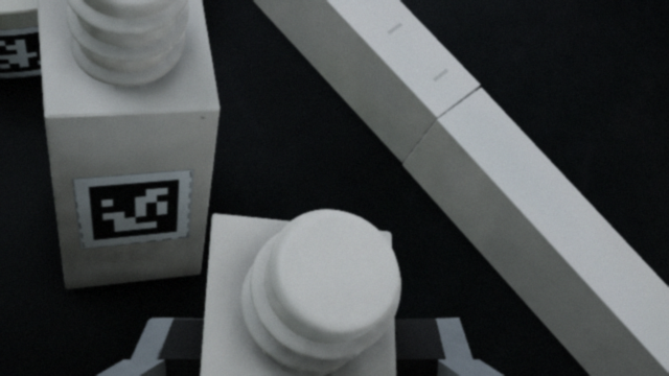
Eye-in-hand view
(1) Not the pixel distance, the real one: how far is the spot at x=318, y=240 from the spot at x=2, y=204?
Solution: Straight line: 11.9 centimeters.
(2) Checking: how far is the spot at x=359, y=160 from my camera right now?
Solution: The camera is 23.1 centimeters from the spot at x=359, y=160.
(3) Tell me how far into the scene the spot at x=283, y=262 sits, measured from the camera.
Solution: I'd say 10.9 centimeters.
